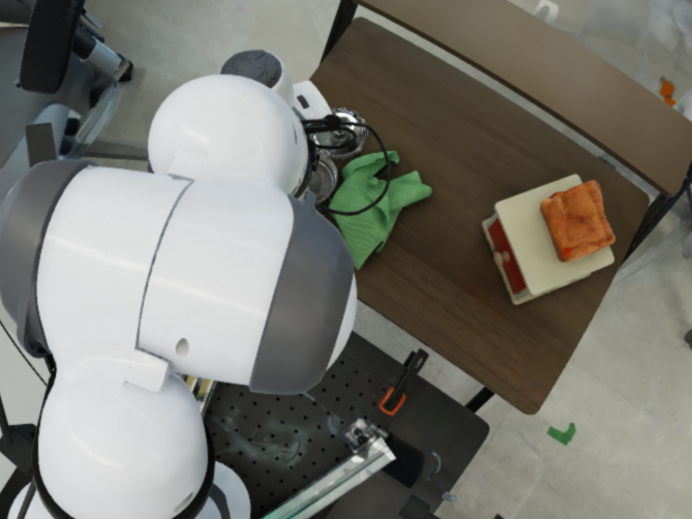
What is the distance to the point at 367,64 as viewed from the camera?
1.084 m

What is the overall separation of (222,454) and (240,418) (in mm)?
63

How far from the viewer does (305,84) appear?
2.732 feet

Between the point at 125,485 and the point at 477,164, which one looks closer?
the point at 125,485

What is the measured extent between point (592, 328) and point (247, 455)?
1.173 meters

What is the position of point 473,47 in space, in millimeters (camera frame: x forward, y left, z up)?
(954, -212, 337)

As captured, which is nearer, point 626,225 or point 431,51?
point 626,225

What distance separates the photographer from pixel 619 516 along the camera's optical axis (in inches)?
62.79

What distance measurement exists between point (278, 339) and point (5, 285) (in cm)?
15.5

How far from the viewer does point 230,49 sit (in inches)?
73.17

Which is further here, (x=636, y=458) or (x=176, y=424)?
(x=636, y=458)

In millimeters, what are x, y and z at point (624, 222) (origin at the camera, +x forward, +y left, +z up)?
(1029, -492, 67)

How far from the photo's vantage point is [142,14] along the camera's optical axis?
188.8cm

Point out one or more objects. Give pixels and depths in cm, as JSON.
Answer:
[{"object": "orange-brown block", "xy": [578, 207], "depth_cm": 85.6}]

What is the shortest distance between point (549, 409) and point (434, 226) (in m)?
0.893

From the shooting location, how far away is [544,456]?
1629 mm

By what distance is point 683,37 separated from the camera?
1.890m

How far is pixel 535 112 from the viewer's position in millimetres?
1822
